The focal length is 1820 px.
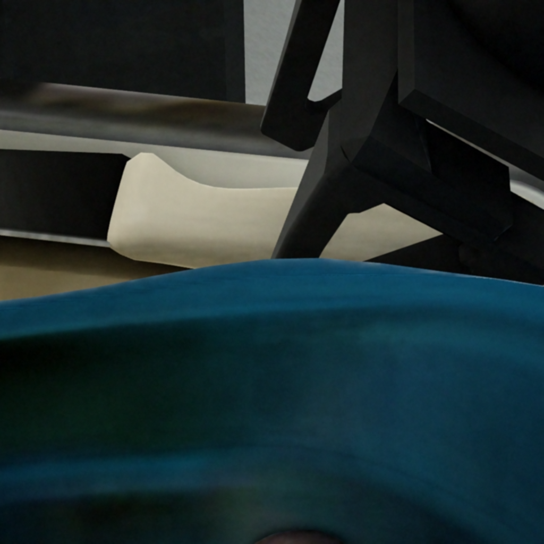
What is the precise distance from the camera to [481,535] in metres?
0.397

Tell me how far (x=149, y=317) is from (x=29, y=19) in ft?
1.641

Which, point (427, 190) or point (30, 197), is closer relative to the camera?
point (427, 190)

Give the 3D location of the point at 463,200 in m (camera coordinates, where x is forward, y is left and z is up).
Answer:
(0.417, -0.044, 0.016)

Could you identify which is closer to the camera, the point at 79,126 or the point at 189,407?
the point at 189,407

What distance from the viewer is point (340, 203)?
1.394ft

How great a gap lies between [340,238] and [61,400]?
0.173 m

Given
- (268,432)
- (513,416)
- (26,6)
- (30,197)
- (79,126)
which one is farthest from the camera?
(26,6)

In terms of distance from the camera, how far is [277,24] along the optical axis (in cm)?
127.3

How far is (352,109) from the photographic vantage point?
1.364 ft

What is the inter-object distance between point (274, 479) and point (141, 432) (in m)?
0.031

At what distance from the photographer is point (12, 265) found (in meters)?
0.570

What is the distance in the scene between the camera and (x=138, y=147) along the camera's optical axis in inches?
23.72

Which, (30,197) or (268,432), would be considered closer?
(268,432)

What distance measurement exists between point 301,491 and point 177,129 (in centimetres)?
23.7

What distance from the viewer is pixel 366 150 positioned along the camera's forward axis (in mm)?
407

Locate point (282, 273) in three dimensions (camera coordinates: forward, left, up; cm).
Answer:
(37.7, -0.2, 0.0)

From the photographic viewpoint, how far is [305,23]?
0.486 metres

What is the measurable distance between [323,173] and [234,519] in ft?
0.265

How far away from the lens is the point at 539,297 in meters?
0.358

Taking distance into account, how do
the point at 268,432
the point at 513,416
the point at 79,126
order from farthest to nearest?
the point at 79,126 > the point at 268,432 > the point at 513,416

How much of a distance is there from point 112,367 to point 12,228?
185 millimetres

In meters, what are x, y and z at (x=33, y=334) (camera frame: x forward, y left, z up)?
(0.379, 0.050, -0.013)
